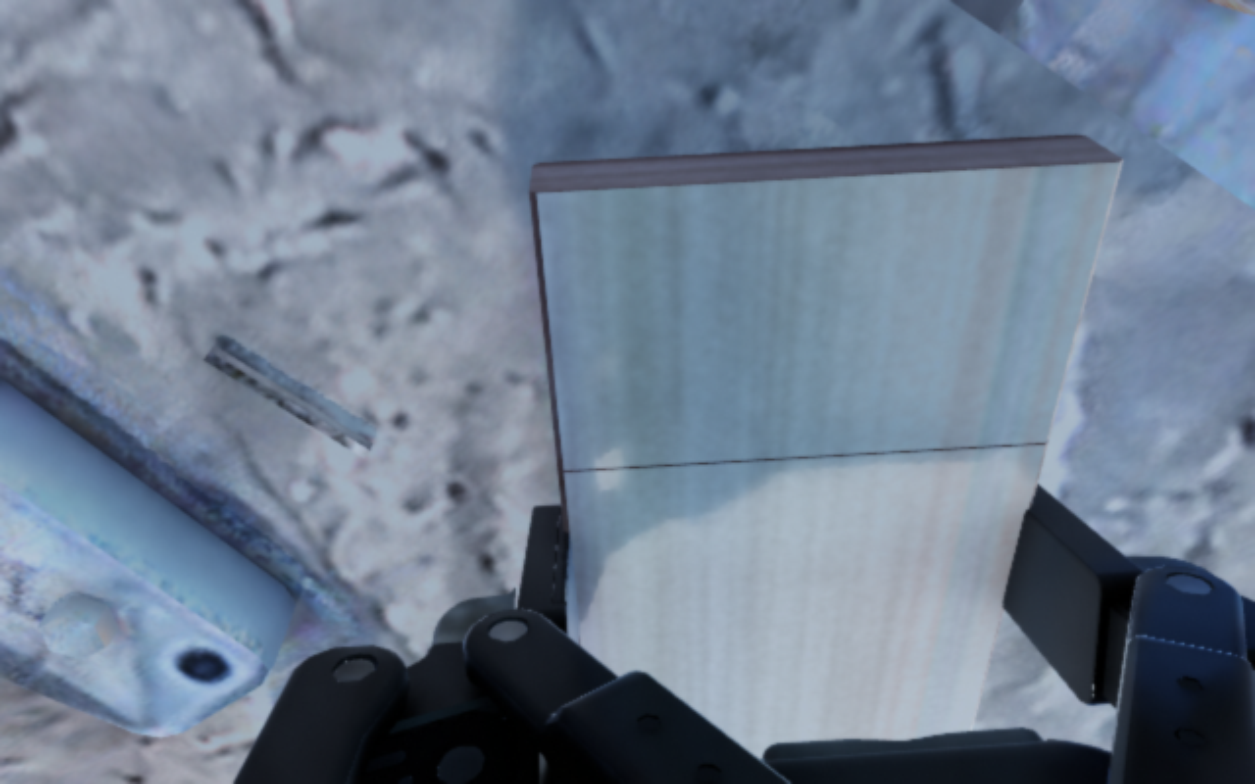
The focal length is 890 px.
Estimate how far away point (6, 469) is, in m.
0.197
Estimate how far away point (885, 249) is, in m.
0.119
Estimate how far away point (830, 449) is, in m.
0.137
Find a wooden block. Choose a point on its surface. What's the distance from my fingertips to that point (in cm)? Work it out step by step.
Where the fingertips would meet: pixel (773, 518), depth ≈ 17.0 cm
Wooden block: pixel (708, 293), depth ≈ 12.2 cm
Ahead = object depth − fingertip depth = 12.2 − 17.0 = -4.8 cm
Right of the fingertips ≈ -1.7 cm
Down from the fingertips ≈ -3.8 cm
Distance = √(ahead² + right² + down²) = √((-4.8)² + (-1.7)² + (-3.8)²) = 6.4 cm
